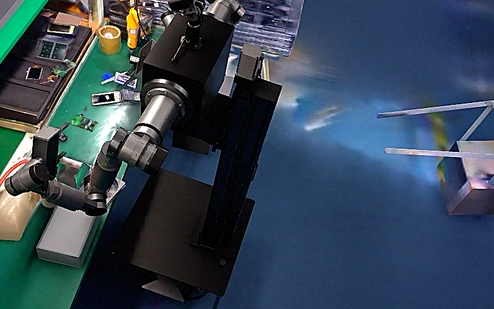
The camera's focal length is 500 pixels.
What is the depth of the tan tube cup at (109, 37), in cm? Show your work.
True span ~ 12.3 cm
Edges: (109, 25), (109, 53)
Apparent span = 53 - 25 = 28 px
Depth = focal length * true span / apparent span = 500 * 12.3 / 28 = 219.6 cm
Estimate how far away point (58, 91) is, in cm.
190.8
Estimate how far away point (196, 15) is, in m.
1.32
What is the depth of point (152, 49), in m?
1.39
